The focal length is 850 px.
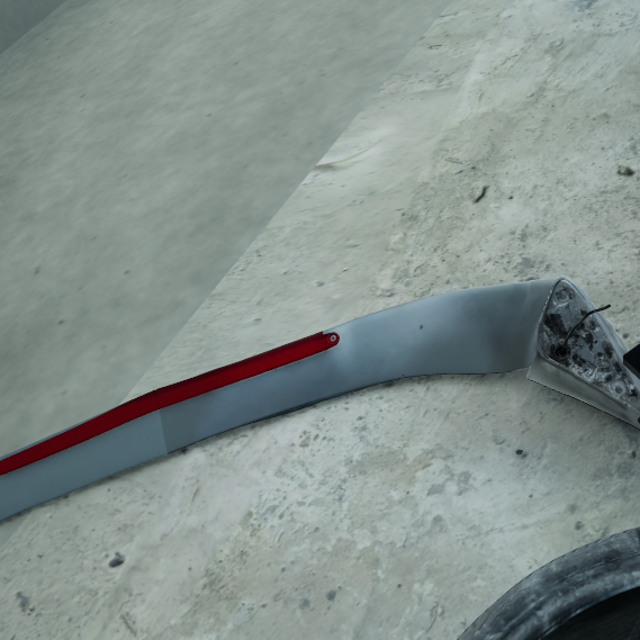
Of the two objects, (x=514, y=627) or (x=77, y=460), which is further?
(x=77, y=460)

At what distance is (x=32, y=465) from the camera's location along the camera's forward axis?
158.3 centimetres

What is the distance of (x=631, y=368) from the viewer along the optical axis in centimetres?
105.5

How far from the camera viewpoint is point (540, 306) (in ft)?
4.12

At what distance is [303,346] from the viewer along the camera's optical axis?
4.875 feet

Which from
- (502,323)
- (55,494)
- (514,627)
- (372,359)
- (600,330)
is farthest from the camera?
(55,494)

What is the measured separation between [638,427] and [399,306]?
0.45 m

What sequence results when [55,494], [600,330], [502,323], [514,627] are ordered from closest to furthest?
[514,627]
[600,330]
[502,323]
[55,494]

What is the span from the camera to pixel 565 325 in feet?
3.94

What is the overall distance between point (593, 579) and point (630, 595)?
0.14m

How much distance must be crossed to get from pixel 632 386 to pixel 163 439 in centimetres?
79.7

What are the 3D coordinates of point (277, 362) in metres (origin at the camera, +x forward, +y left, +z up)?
(1.490, 0.075, -0.075)

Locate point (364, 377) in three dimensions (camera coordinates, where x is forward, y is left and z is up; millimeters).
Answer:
(1424, -75, -96)

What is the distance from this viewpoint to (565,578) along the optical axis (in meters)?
0.77

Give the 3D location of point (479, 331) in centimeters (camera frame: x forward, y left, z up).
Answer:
(135.4, -25.5, -1.8)

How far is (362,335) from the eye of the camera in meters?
1.46

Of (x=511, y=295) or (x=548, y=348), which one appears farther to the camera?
(x=511, y=295)

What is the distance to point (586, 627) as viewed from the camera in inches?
35.06

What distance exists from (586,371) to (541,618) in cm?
49.5

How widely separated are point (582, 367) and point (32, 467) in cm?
100.7

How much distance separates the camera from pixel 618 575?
29.67 inches

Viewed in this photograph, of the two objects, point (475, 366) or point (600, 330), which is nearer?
point (600, 330)

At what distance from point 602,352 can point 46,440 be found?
3.308ft
